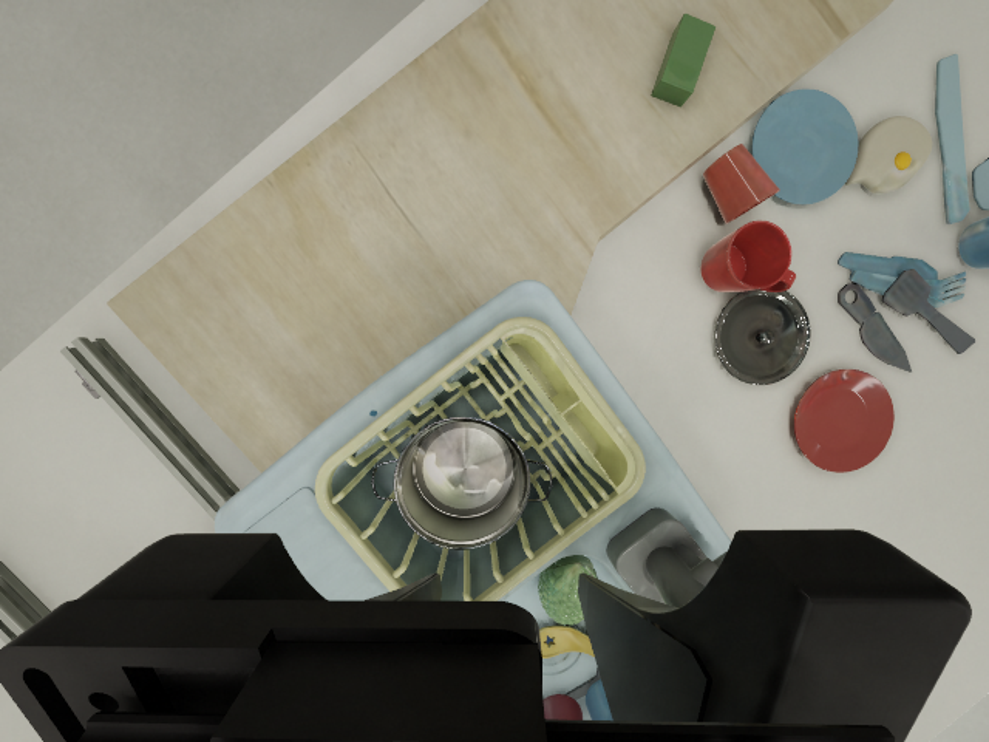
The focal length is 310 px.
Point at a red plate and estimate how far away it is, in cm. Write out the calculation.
Pixel: (855, 405)
Endpoints: (844, 369), (844, 472)
Size in pixels = 472 − 369 = 103 px
True size ≈ 10.5 cm
Distance = focal length × true size / size in pixels = 310 × 10.5 / 103 = 31.6 cm
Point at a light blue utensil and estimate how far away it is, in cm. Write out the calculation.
Pixel: (952, 161)
Endpoints: (944, 57), (957, 222)
Size in pixels = √((957 − 944)² + (222 − 57)²) = 166 px
True size ≈ 15.7 cm
Distance = focal length × true size / size in pixels = 310 × 15.7 / 166 = 29.3 cm
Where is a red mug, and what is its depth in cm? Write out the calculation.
Pixel: (756, 249)
Endpoints: (747, 222), (747, 290)
Size in pixels = 290 − 222 = 68 px
True size ≈ 5.9 cm
Distance = focal length × true size / size in pixels = 310 × 5.9 / 68 = 26.9 cm
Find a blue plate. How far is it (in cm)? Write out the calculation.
Pixel: (810, 152)
Endpoints: (805, 89), (805, 203)
Size in pixels = 203 − 89 = 114 px
True size ≈ 10.4 cm
Distance = focal length × true size / size in pixels = 310 × 10.4 / 114 = 28.3 cm
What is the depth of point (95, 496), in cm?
28.7
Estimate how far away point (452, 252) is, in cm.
27.9
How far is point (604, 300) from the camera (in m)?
0.300
